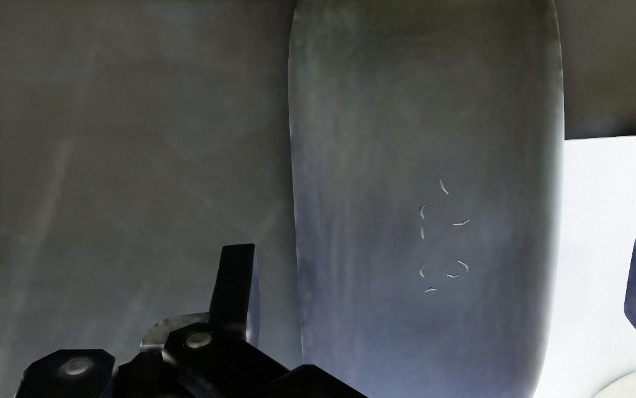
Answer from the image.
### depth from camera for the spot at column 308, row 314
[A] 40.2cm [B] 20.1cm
[B] 20.1cm

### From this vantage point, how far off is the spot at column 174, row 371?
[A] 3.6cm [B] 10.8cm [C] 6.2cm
[B] 10.8cm

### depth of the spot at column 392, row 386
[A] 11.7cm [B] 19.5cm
[B] 19.5cm

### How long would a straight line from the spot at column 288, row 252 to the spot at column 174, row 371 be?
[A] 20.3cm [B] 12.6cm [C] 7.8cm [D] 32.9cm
[B] 12.6cm

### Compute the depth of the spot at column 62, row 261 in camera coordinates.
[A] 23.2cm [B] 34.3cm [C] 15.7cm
[A] 23.2cm

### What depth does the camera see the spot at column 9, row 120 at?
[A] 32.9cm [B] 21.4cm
[B] 21.4cm

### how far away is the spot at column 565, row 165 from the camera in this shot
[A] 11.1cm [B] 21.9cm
[B] 21.9cm

